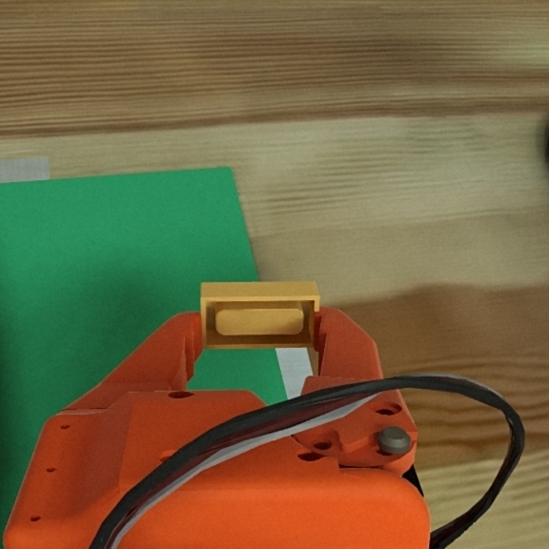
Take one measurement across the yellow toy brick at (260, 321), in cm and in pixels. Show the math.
Actual size ≈ 1.8 cm
Edges: (260, 282), (261, 347)
Apparent size = √((261 − 260)² + (347 − 282)²) = 65 px
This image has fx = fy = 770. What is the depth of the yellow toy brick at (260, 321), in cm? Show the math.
Distance from the camera = focal length × actual size ÷ apparent size = 770 × 1.8 ÷ 65 = 21.3 cm
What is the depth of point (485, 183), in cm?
38.3
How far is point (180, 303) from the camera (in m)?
0.311
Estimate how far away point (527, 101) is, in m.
0.413
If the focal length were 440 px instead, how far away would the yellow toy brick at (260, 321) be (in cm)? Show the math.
Distance from the camera = focal length × actual size ÷ apparent size = 440 × 1.8 ÷ 65 = 12.2 cm
